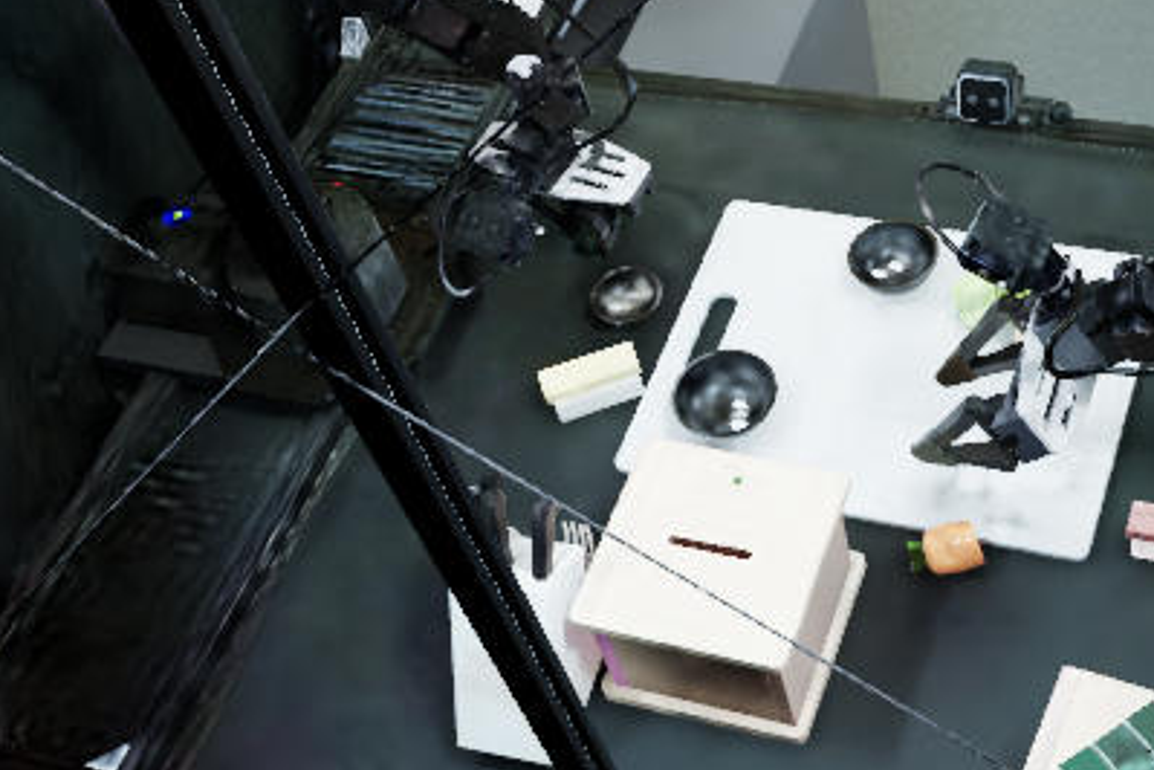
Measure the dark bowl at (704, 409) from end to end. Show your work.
Real size ≈ 8.1 cm
Edges: (670, 395), (778, 395)
Size in the image = 778 - 670 = 108 px
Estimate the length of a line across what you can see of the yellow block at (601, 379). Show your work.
Real size ≈ 7.7 cm
Edges: (544, 399), (638, 367)
Size in the image = √((638 - 544)² + (399 - 367)²) = 99 px
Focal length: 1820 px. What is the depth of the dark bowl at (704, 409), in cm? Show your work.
Depth = focal length · real size / size in the image = 1820 · 8.1 / 108 = 136.5 cm
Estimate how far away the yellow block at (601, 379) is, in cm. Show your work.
Depth = focal length · real size / size in the image = 1820 · 7.7 / 99 = 141.6 cm
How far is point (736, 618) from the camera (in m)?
1.16
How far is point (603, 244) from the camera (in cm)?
147.6
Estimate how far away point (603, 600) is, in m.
1.18
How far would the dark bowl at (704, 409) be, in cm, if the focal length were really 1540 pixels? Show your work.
Depth = focal length · real size / size in the image = 1540 · 8.1 / 108 = 115.5 cm
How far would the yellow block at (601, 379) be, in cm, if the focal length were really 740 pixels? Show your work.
Depth = focal length · real size / size in the image = 740 · 7.7 / 99 = 57.6 cm
